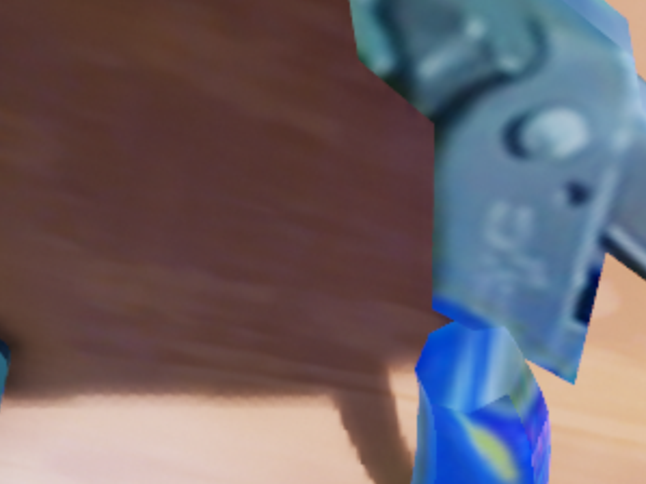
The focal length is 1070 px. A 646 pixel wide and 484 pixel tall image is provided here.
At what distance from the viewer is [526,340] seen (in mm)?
90

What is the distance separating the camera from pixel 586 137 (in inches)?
2.83

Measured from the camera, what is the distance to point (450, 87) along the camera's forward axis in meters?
0.070

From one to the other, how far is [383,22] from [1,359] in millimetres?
119

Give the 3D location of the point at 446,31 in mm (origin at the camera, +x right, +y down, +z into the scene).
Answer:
(8, -13, 67)

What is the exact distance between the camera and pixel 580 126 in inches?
2.81

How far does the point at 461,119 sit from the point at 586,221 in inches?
0.54

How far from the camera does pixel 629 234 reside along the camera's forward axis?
79 mm

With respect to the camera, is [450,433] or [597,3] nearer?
[597,3]

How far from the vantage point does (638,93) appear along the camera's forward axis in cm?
6.9

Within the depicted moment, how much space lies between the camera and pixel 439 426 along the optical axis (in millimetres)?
89

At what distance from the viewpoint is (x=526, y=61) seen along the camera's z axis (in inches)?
2.67

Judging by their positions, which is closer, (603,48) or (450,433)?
(603,48)

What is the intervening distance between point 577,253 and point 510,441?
0.018m

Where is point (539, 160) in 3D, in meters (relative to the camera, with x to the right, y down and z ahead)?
(0.015, -0.006, 0.074)
